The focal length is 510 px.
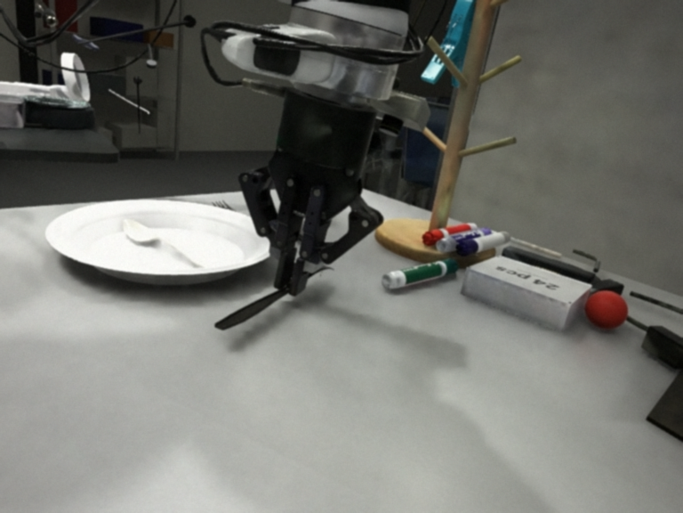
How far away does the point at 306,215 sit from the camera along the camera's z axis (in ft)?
1.38

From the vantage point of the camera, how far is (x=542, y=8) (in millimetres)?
1255

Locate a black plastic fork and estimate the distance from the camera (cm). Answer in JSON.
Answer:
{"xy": [244, 315], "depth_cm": 40.4}

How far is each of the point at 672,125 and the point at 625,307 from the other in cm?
81.9

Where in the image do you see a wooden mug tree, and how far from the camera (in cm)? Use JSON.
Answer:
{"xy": [408, 235], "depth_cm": 68.9}

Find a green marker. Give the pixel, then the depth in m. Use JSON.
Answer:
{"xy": [399, 278], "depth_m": 0.538}

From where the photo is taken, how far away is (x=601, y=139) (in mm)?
1209

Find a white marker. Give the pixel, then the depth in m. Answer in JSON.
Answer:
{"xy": [484, 244], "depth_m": 0.655}

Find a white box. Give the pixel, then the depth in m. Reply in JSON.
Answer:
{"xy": [526, 281], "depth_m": 0.534}

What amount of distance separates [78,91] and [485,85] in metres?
1.00

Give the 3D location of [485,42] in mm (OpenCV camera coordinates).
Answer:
(175, -261, 618)

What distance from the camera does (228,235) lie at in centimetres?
60.6

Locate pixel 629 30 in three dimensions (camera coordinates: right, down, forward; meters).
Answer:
(0.646, -0.507, 1.138)

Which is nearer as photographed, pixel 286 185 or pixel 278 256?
pixel 286 185

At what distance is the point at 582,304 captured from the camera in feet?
1.79

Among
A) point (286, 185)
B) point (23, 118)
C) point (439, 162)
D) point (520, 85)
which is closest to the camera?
point (286, 185)

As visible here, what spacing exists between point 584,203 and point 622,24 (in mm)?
409

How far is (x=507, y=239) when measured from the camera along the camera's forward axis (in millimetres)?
705

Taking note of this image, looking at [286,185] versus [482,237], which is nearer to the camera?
[286,185]

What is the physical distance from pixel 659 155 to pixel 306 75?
1081mm

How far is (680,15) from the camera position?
3.513ft

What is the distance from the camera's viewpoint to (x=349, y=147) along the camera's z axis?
387 millimetres

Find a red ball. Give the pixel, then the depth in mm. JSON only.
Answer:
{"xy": [603, 307], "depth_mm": 508}
